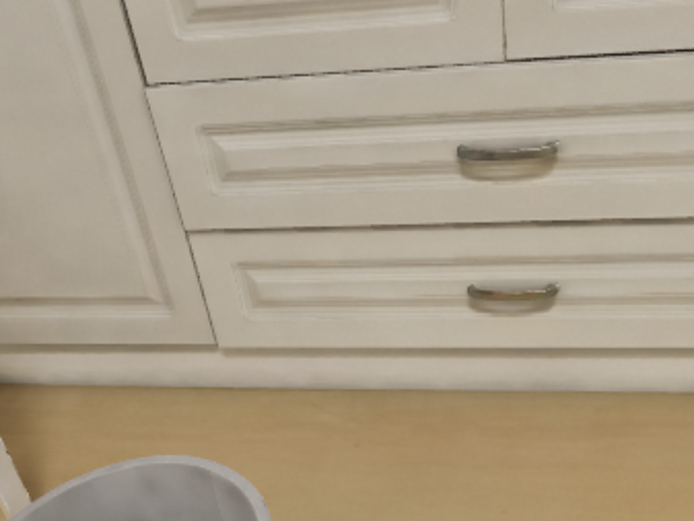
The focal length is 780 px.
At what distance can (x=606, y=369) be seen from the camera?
0.965m

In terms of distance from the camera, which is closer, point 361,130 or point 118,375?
point 361,130

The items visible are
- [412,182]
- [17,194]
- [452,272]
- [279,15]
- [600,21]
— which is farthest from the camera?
[17,194]

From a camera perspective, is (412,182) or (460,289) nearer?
(412,182)

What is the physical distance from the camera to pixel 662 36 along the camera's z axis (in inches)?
29.00

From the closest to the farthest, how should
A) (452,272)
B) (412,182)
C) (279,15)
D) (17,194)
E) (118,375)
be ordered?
(279,15)
(412,182)
(452,272)
(17,194)
(118,375)

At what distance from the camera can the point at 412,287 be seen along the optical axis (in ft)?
3.101

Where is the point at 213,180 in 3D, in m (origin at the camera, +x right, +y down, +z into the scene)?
(-0.156, -0.094, 0.925)

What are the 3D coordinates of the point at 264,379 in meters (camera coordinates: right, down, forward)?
(-0.114, 0.167, 1.096)

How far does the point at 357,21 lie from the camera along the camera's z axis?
2.628ft

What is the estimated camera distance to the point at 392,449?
3.137 ft

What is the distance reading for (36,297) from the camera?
108.7cm

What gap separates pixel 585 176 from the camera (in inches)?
32.32

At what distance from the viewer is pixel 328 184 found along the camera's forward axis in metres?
0.896

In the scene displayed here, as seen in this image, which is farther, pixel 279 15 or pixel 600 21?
pixel 279 15

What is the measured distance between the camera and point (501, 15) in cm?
76.4

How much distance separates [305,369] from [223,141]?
1.127ft

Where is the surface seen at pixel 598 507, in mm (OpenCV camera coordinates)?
(274, 270, 827)

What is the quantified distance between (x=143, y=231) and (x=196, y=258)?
75 millimetres

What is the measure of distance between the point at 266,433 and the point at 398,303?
9.66 inches

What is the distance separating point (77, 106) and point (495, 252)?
509mm

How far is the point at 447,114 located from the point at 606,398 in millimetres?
432

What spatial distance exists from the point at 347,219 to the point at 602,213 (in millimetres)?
291
